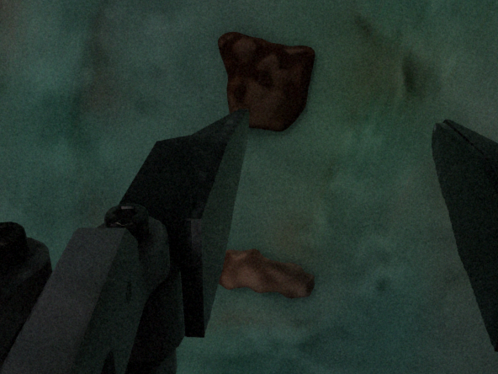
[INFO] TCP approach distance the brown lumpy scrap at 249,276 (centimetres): 3
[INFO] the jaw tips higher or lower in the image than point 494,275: higher
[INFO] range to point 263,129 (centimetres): 18
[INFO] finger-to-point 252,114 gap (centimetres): 4
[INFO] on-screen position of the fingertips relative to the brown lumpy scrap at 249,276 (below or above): above
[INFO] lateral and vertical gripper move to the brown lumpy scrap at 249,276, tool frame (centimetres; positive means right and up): [-3, -7]
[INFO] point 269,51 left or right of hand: left
